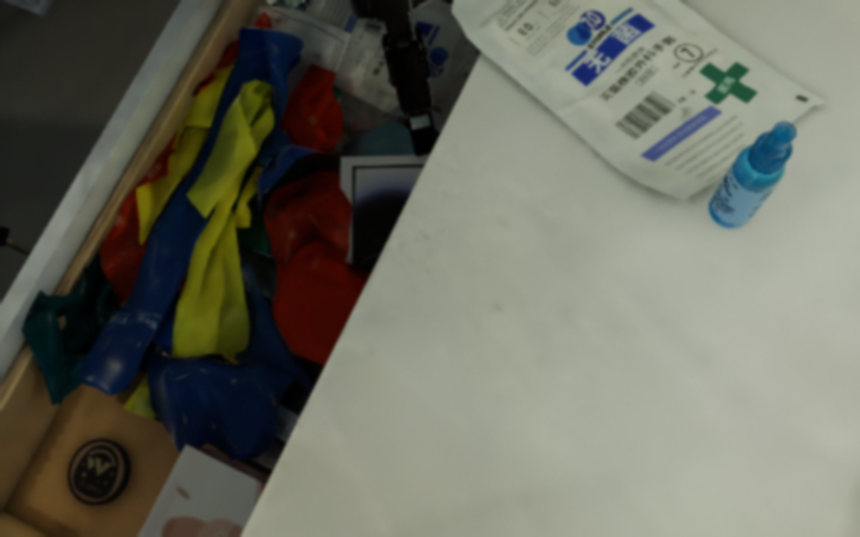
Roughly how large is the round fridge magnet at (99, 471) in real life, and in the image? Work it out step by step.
Real span ≈ 6.2 cm
Endpoints: (99, 438), (99, 505)
Apparent span = 505 - 438 = 67 px
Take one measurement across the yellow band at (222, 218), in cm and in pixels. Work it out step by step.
Real span ≈ 24.6 cm
Endpoints: (207, 353), (237, 97)
Apparent span = sqrt((237 - 207)^2 + (353 - 97)^2) = 258 px
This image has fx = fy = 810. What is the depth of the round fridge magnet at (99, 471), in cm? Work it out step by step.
Depth = focal length * real span / apparent span = 810 * 6.2 / 67 = 75.0 cm
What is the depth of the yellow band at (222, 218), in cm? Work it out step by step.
Depth = focal length * real span / apparent span = 810 * 24.6 / 258 = 77.2 cm
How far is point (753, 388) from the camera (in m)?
0.544
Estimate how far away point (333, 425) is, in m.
0.566
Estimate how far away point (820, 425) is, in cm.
53.3
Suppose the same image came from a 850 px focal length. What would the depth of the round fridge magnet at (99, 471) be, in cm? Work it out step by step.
Depth = focal length * real span / apparent span = 850 * 6.2 / 67 = 78.7 cm
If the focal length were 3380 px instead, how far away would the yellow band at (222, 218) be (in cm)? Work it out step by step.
Depth = focal length * real span / apparent span = 3380 * 24.6 / 258 = 322.3 cm
